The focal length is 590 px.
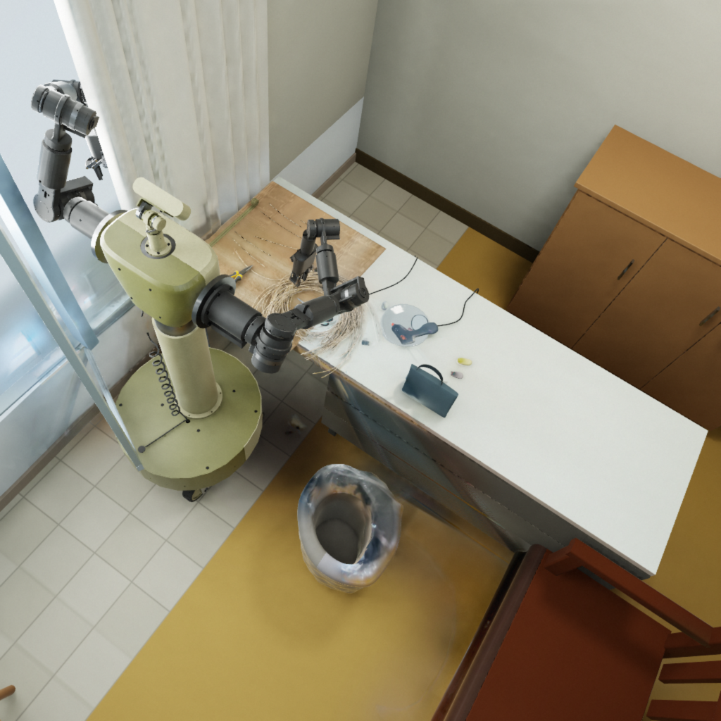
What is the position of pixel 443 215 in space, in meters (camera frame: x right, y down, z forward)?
(0.498, -0.872, 3.577)

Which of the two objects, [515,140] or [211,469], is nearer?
[211,469]

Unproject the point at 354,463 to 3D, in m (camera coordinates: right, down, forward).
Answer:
(-0.028, 0.479, 2.758)

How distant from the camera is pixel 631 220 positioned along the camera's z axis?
2.40m

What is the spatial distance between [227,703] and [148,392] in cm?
123.3

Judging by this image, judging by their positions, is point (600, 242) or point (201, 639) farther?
point (600, 242)

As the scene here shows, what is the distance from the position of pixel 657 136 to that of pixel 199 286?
2.13 metres

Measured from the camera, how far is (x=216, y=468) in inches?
90.61

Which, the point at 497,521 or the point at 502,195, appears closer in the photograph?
the point at 497,521

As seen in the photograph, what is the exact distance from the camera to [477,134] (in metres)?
3.08

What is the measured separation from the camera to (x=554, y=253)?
2.75 m

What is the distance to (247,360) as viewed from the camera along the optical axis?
2948 mm

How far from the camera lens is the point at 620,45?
239.8 centimetres

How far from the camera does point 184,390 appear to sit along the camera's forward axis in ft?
7.22

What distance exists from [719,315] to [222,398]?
210.2 cm

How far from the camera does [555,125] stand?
2.80 m

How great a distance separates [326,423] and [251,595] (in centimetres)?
76.8

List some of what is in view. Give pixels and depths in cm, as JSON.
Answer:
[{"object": "dark blue-grey box", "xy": [419, 388], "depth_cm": 208.2}, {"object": "round grey disc", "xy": [406, 312], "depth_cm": 232.9}]
